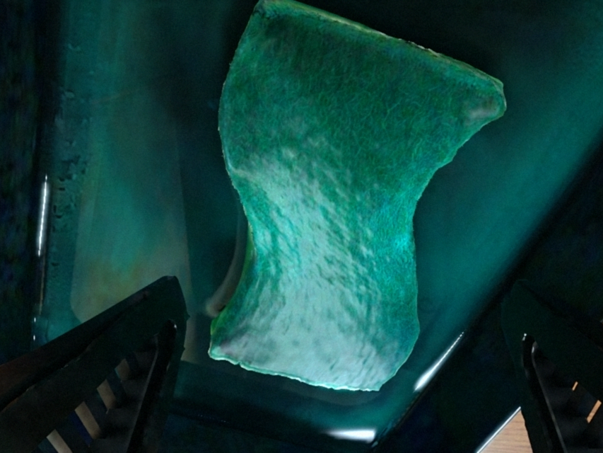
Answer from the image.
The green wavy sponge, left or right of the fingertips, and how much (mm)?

Left 3 mm

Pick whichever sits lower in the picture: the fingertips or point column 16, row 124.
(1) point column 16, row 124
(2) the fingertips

(2) the fingertips

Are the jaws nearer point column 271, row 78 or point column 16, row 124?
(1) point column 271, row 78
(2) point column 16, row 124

(1) point column 271, row 78

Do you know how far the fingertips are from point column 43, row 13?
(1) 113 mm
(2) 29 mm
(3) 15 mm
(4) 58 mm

(1) 113 mm

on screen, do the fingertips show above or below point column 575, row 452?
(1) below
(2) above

(2) above

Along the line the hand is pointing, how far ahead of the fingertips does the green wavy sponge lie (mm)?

21 mm

